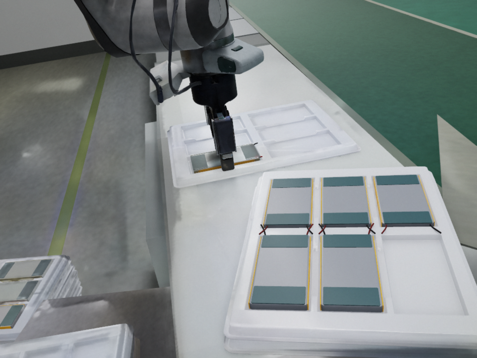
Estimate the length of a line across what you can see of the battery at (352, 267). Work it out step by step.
Actual size ≈ 6.4 cm
Edge pixels: (320, 268), (378, 267)
Size in the image = √((378 - 320)² + (268 - 267)²) = 58 px
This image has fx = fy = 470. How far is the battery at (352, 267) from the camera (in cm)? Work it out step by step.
Distance = focal length × actual size / size in the image = 470 × 6.4 / 58 = 51.9 cm
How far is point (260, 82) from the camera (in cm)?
122.3
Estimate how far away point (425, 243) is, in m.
0.57
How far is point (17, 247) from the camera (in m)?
2.04
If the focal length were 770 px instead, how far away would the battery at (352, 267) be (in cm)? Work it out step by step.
Distance = focal length × actual size / size in the image = 770 × 6.4 / 58 = 85.0 cm
